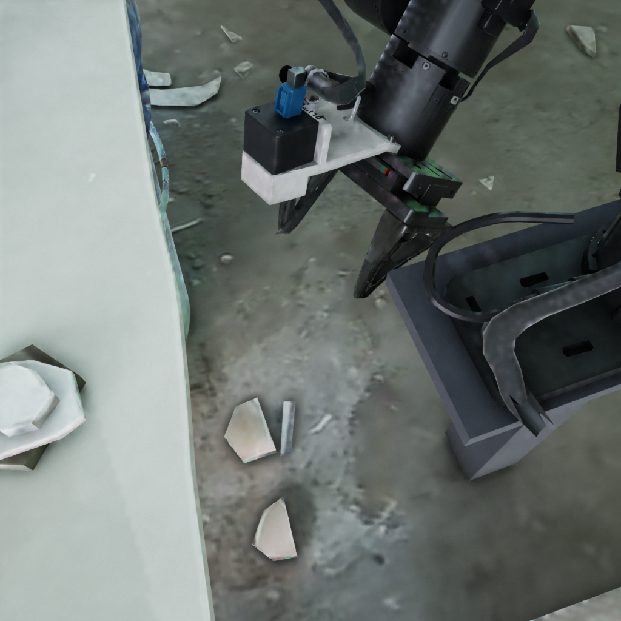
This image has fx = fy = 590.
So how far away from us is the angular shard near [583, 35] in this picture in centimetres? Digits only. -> 86.3
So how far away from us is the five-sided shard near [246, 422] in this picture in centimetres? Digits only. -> 58.5
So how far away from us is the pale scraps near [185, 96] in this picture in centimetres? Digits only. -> 81.6
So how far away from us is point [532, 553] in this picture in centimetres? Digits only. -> 53.2
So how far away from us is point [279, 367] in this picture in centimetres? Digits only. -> 62.3
